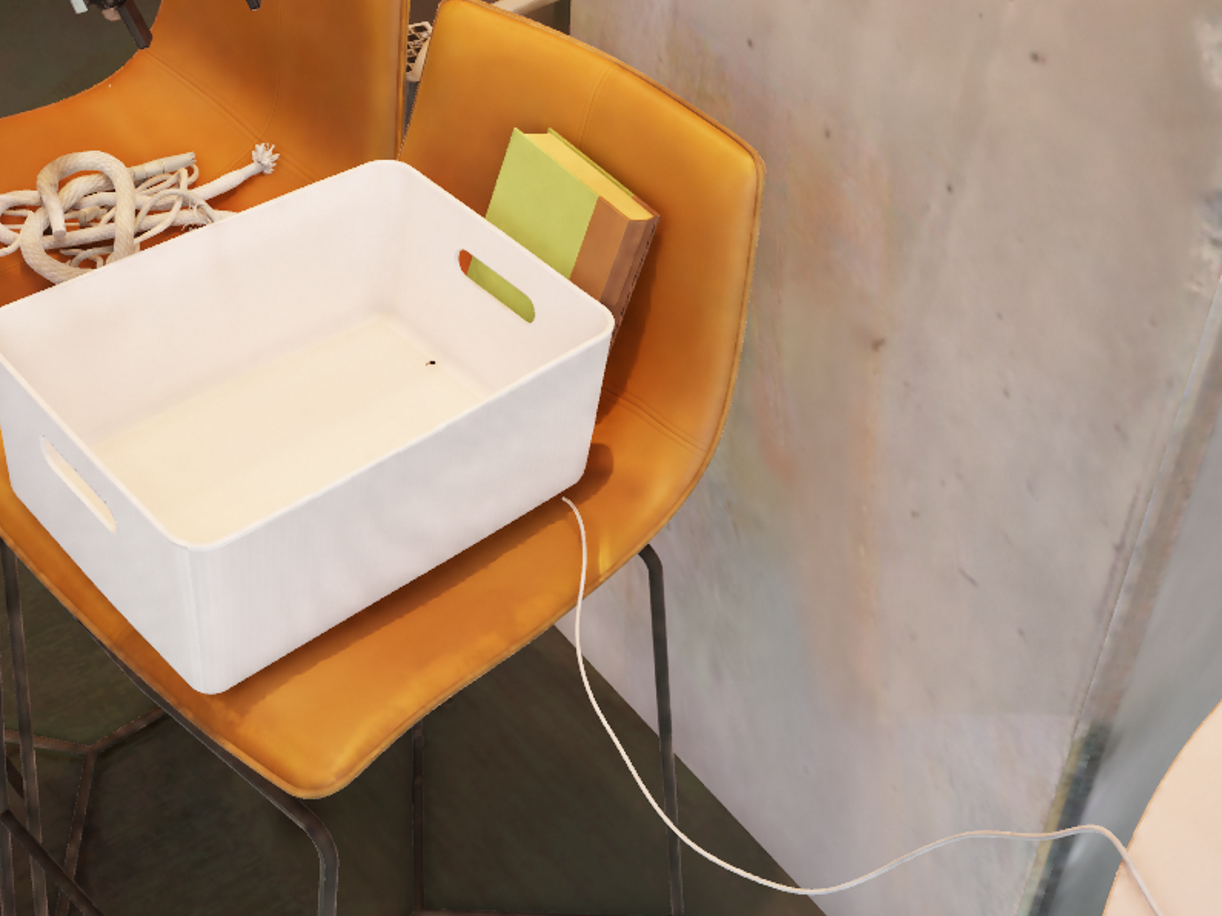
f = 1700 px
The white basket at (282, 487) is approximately 0.41 metres in width.
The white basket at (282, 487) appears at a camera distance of 1.32 metres.
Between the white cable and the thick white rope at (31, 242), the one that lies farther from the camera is the thick white rope.
